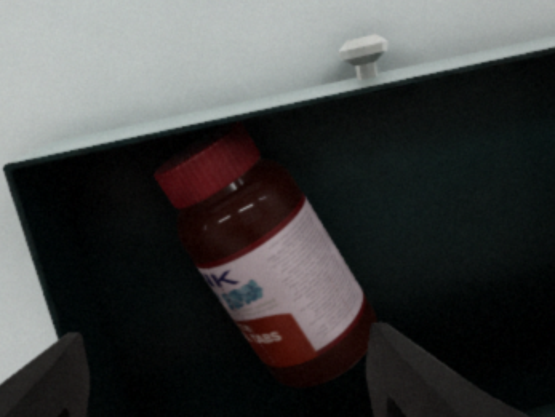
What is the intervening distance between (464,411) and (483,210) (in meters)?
0.169

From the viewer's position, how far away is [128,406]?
213 millimetres

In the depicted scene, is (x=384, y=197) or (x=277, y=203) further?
(x=384, y=197)

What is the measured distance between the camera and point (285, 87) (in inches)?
8.28

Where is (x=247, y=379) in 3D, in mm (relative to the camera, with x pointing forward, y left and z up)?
(230, 13, -72)

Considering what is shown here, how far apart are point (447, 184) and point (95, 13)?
0.150m

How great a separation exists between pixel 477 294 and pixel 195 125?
15.2 centimetres

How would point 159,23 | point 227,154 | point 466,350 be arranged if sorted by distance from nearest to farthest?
1. point 227,154
2. point 159,23
3. point 466,350

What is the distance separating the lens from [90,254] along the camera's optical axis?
20.6 centimetres

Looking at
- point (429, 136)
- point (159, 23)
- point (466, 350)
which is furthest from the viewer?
point (466, 350)

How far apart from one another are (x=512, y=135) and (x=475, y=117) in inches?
0.70

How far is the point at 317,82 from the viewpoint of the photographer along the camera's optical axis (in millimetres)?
212

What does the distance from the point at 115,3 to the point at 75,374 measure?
0.139 meters

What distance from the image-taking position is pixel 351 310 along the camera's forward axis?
186 mm

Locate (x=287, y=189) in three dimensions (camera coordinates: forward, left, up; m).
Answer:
(0.177, -0.003, 0.006)

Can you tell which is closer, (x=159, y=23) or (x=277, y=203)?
(x=277, y=203)

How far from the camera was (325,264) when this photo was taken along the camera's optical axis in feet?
0.596

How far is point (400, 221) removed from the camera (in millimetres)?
226

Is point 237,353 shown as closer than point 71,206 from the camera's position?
No

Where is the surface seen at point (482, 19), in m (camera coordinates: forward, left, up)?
(0.219, -0.079, 0.073)

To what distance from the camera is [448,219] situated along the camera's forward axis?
9.05 inches

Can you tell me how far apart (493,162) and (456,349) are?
0.082 m

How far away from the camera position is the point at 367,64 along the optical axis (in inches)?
7.51
